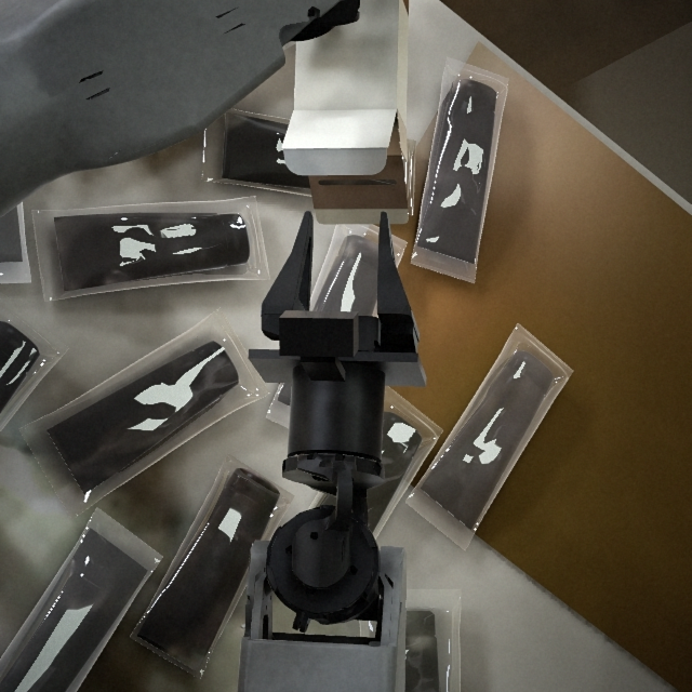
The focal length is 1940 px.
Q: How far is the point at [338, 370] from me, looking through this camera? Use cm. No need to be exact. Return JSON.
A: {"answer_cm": 111}
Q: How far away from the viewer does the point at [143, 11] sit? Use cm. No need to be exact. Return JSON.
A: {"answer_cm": 92}
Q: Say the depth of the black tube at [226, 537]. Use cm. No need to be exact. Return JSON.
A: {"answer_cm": 131}
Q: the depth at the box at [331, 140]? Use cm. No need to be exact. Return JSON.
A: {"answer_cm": 114}
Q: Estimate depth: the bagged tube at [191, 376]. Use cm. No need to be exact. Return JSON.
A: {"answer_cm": 132}
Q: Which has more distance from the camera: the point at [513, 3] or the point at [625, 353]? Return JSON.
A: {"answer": "point at [513, 3]"}
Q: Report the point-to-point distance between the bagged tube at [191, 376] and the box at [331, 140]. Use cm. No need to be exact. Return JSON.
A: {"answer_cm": 25}
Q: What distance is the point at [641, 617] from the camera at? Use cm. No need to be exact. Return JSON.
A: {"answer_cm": 148}
